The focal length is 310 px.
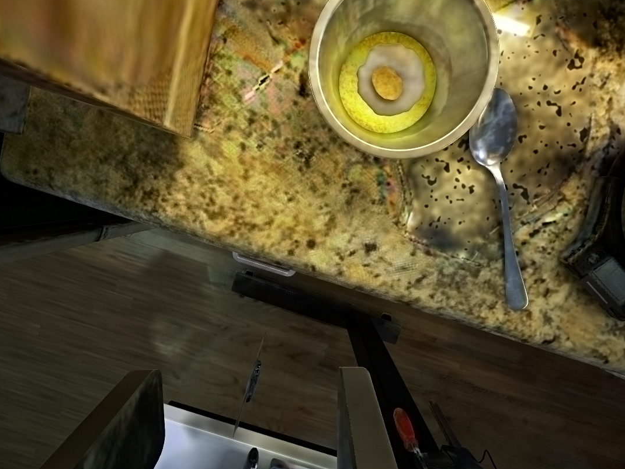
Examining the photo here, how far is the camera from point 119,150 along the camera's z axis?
0.912 ft

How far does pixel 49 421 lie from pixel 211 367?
0.762m

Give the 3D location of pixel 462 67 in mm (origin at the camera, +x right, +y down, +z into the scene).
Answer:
(119, -133, 246)

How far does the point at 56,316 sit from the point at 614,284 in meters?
1.659

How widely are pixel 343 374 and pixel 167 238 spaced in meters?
1.271

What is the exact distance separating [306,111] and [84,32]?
0.582ft

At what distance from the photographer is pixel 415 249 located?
0.297 meters

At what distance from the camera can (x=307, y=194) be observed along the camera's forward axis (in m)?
0.287

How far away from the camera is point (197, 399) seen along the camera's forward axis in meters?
1.300

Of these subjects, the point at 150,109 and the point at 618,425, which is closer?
the point at 150,109

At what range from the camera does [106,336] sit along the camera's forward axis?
1.253 m

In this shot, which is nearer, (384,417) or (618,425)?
(384,417)

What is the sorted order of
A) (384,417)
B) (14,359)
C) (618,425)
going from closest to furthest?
(384,417), (14,359), (618,425)

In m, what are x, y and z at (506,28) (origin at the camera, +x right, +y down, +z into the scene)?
(0.168, -0.180, 0.270)

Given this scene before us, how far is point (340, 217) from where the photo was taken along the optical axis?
291 mm

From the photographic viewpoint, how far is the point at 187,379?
4.221 feet

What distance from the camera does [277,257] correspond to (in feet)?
0.972
